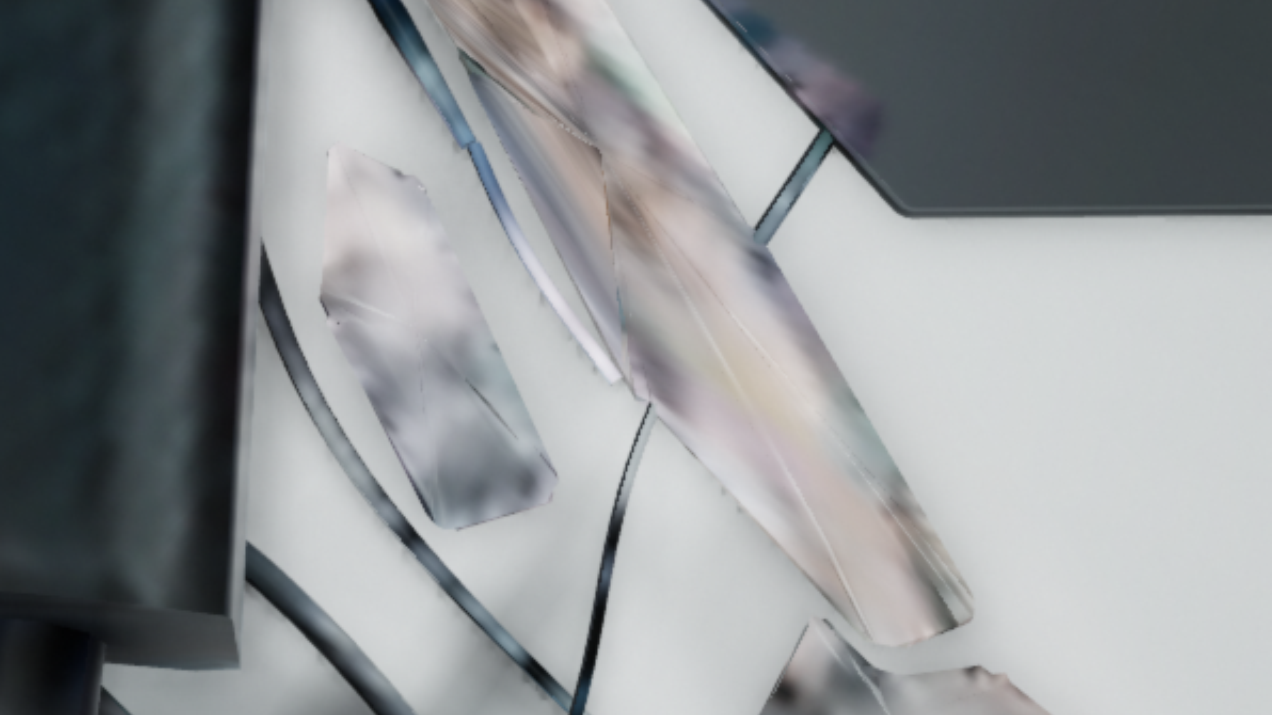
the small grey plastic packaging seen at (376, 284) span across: 0.9 inches.
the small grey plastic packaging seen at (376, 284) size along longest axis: 2.7 inches.
